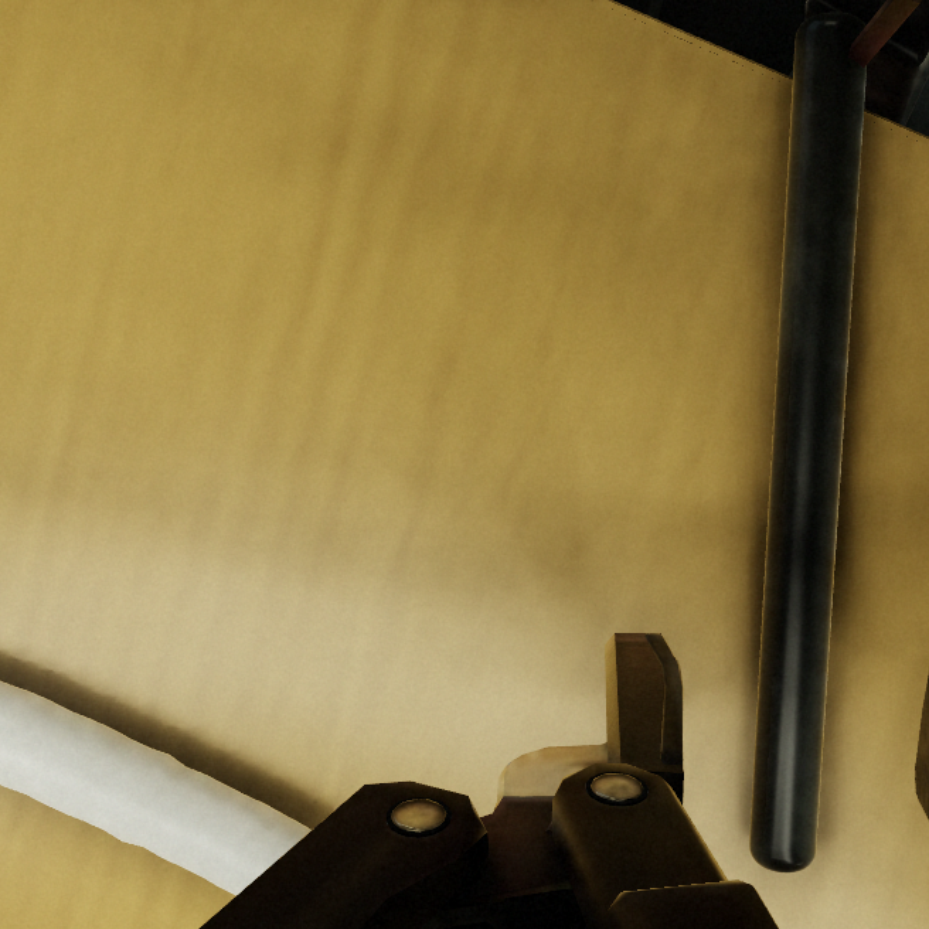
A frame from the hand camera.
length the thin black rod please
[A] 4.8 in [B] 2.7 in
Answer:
A
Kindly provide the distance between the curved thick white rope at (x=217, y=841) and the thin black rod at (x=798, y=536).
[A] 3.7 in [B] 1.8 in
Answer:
A
